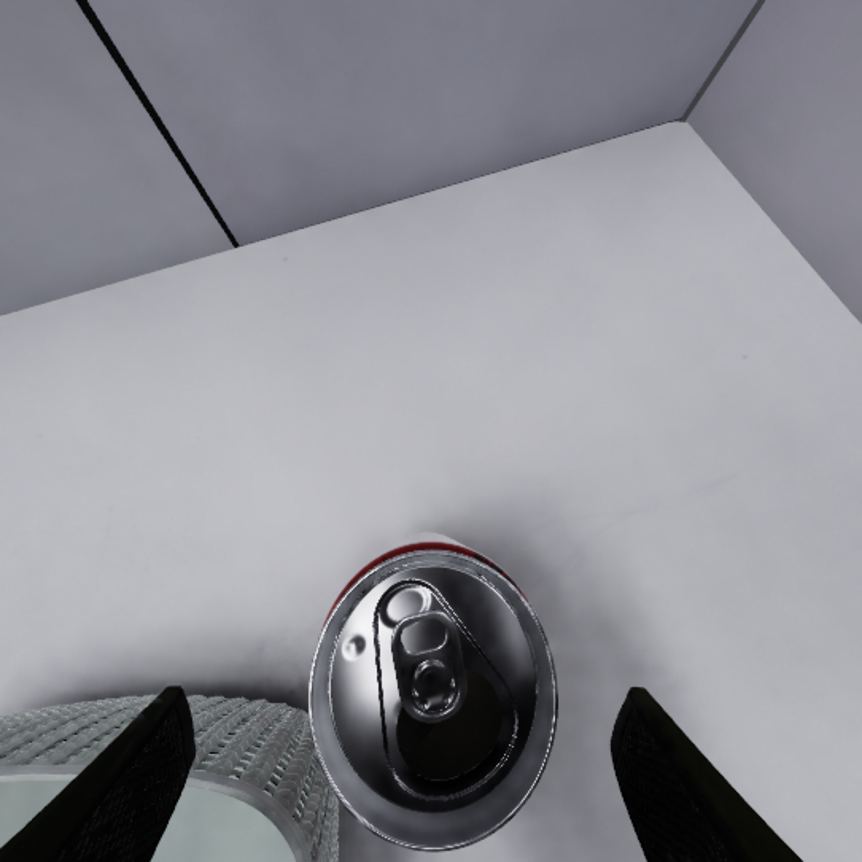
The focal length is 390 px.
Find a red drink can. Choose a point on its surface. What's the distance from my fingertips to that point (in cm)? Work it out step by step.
Where the fingertips would meet: at (404, 714), depth ≈ 9.4 cm
Red drink can: at (411, 689), depth ≈ 8.6 cm
Forward = object depth - fingertip depth = 8.6 - 9.4 = -0.8 cm
Right of the fingertips ≈ 0.2 cm
Down from the fingertips ≈ -1.3 cm
Distance = sqrt(forward^2 + right^2 + down^2) = sqrt((-0.8)^2 + 0.2^2 + (-1.3)^2) = 1.5 cm
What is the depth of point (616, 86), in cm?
29.5
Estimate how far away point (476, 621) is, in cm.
9.2
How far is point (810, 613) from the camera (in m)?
0.22
